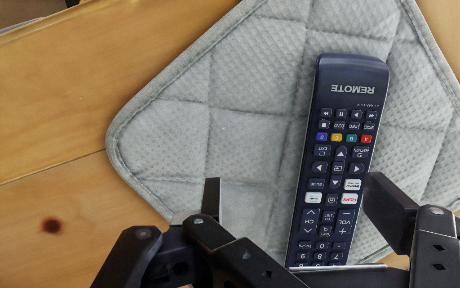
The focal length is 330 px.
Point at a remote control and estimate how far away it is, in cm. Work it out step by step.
Location: (329, 151)
Edges: (301, 157), (369, 168)
Span in the image = √((369 - 301)² + (168 - 157)²) = 69 px
Physical span ≈ 4.4 cm
Distance = focal length · physical span / span in the image = 330 · 4.4 / 69 = 21.0 cm
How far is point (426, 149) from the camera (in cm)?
22.7
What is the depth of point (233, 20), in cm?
19.2
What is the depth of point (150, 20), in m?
0.199
